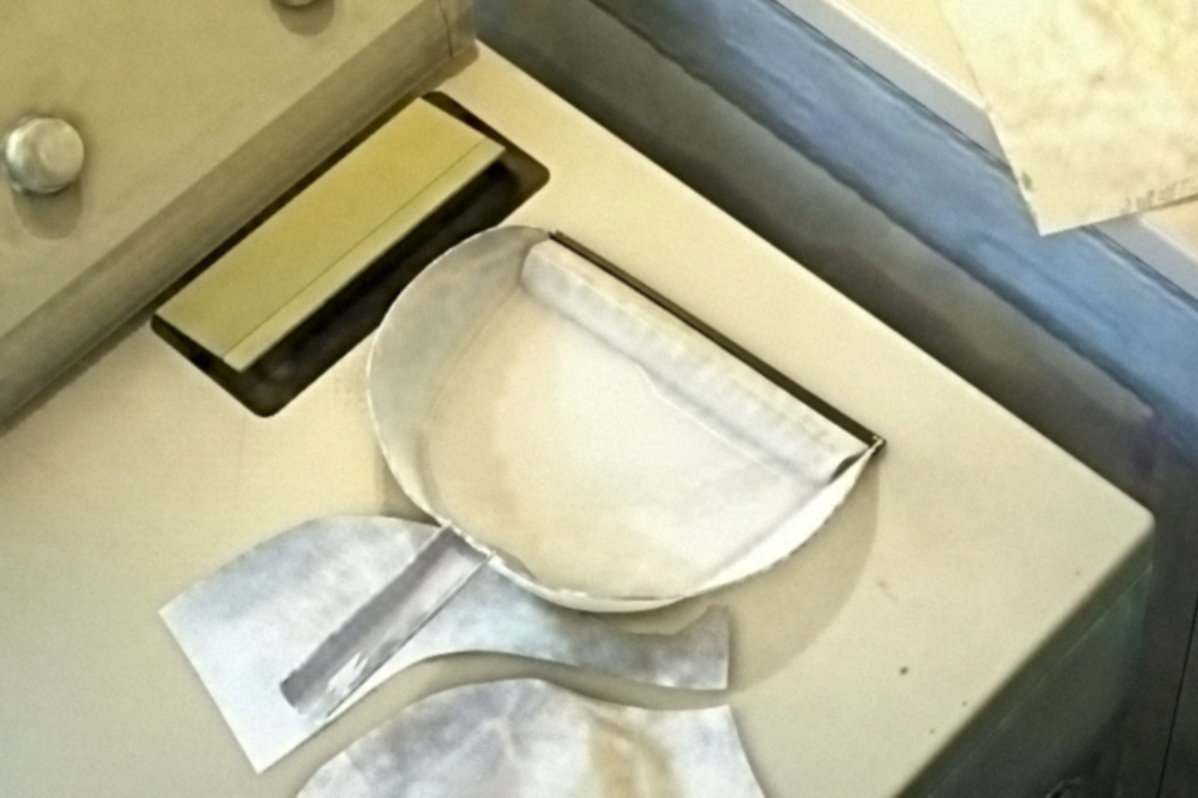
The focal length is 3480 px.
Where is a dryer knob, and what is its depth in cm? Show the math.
Location: (51, 161)
Opposite edges: (42, 114), (42, 198)
Size in the image = 198 - 114 = 84 px
Real size ≈ 4.5 cm
Distance = focal length * real size / size in the image = 3480 * 4.5 / 84 = 186.4 cm
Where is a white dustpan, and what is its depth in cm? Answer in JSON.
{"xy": [523, 399], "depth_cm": 187.7}
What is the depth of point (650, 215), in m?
1.96
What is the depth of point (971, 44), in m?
1.92
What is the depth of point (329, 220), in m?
1.95
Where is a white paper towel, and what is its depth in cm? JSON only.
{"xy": [1119, 11], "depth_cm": 193.4}
